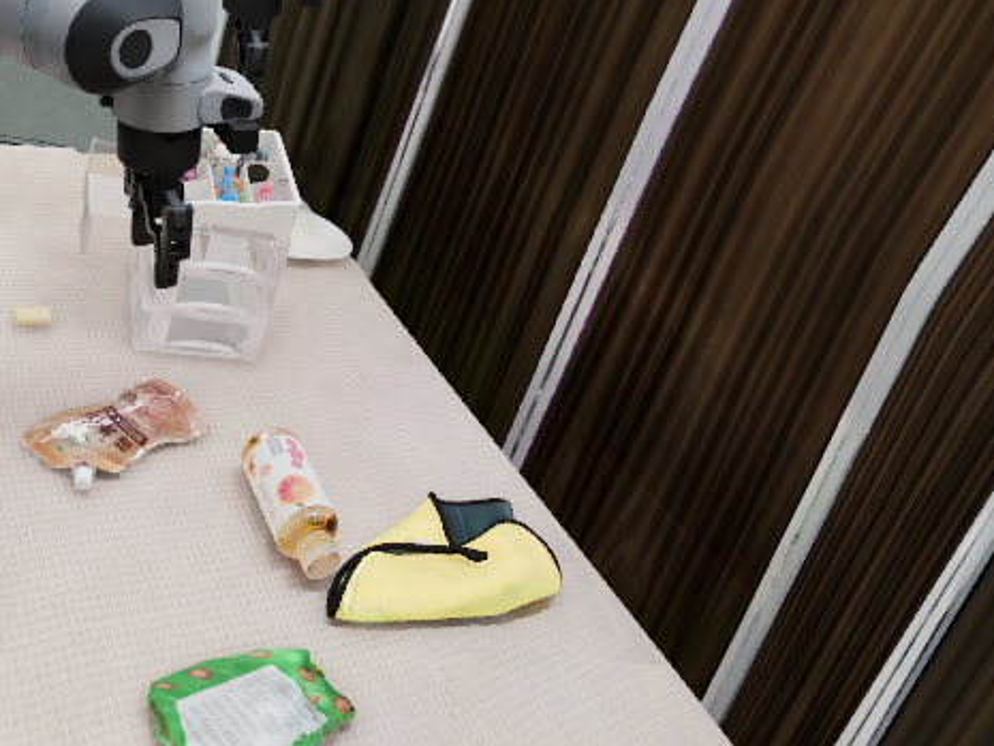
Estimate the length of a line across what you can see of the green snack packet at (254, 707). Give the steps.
Actual size ≈ 15.0 cm
Endpoints: (162, 742), (326, 681)
Size in pixels = sqrt((326 - 162)^2 + (742 - 681)^2) = 175 px
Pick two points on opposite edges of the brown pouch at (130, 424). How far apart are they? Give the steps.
Actual size ≈ 18.4 cm
Endpoints: (43, 459), (192, 401)
Size in pixels = sqrt((192 - 43)^2 + (459 - 401)^2) = 160 px
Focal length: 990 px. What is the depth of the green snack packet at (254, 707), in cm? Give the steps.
Distance = focal length * actual size / size in pixels = 990 * 15.0 / 175 = 84.9 cm
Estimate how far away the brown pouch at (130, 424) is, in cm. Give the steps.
Distance = focal length * actual size / size in pixels = 990 * 18.4 / 160 = 113.8 cm
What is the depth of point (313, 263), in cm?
158.0
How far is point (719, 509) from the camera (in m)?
1.58
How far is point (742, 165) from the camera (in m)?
1.44
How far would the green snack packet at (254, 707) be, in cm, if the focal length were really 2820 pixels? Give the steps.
Distance = focal length * actual size / size in pixels = 2820 * 15.0 / 175 = 241.7 cm
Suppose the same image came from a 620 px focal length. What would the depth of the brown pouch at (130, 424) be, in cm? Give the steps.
Distance = focal length * actual size / size in pixels = 620 * 18.4 / 160 = 71.3 cm
